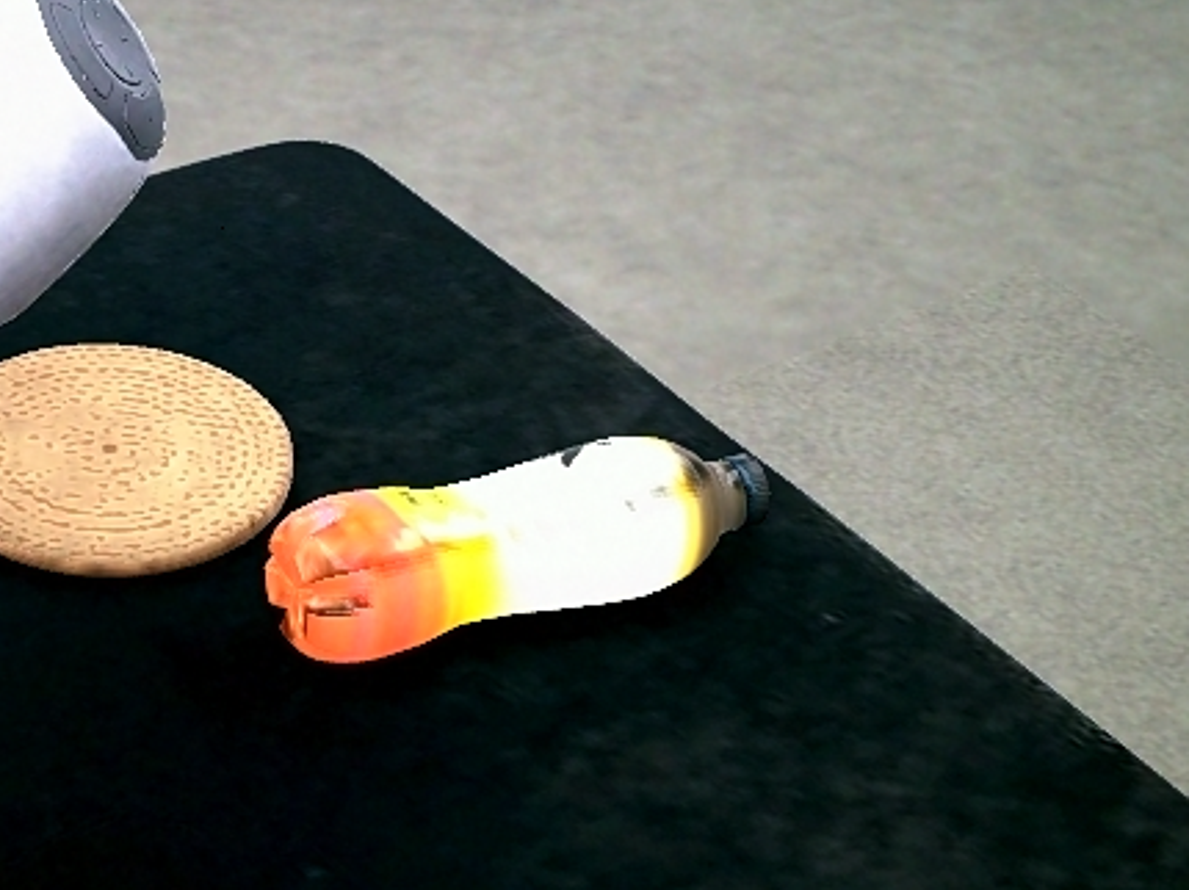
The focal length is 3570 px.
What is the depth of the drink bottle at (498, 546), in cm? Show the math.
True span ≈ 20.3 cm
Edge pixels: (268, 594), (746, 496)
Apparent span = √((746 − 268)² + (594 − 496)²) = 488 px
Depth = focal length × true span / apparent span = 3570 × 20.3 / 488 = 148.5 cm
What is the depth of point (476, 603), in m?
1.405
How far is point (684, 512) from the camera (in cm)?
142.8
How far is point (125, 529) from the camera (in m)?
1.461
